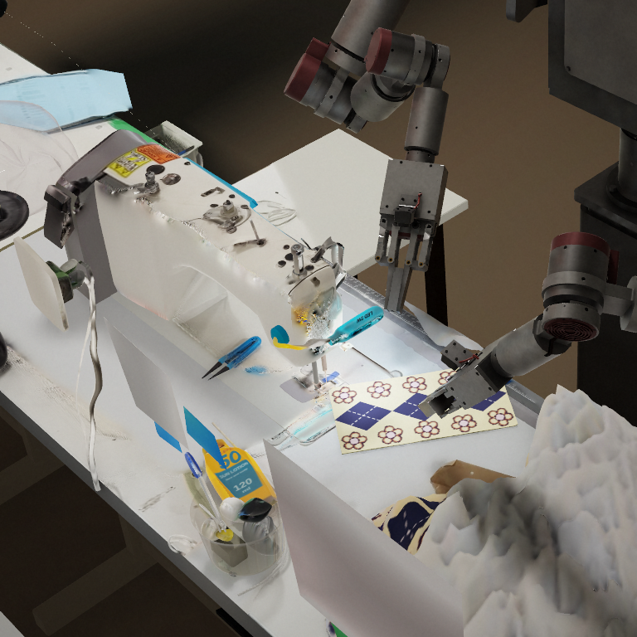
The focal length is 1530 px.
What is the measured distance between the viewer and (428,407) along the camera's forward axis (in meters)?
1.978

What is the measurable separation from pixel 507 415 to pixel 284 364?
334mm

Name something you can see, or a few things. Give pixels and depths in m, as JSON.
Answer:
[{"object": "cable", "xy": [94, 478], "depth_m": 2.043}, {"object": "teal lamp", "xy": [342, 334], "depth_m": 2.020}]

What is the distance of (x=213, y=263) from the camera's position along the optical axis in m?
2.079

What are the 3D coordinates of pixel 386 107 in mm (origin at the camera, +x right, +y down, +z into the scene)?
(103, -317, 2301)

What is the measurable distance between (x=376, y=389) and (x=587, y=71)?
533 millimetres

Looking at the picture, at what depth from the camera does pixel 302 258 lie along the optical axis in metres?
1.972

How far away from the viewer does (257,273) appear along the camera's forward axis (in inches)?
79.54

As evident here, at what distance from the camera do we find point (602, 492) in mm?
1896

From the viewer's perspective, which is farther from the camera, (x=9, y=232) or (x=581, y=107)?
(x=581, y=107)

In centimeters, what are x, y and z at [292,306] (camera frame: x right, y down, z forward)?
(-3.4, -1.6, 198.2)

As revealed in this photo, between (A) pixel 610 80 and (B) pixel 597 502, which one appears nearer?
(B) pixel 597 502

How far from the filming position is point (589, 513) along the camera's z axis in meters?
1.869

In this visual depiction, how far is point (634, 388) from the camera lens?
241.9 cm

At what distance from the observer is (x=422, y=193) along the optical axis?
215.6 centimetres

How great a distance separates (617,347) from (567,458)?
1.654 feet

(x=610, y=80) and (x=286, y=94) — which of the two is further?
(x=286, y=94)

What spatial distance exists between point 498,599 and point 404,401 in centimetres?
40.3
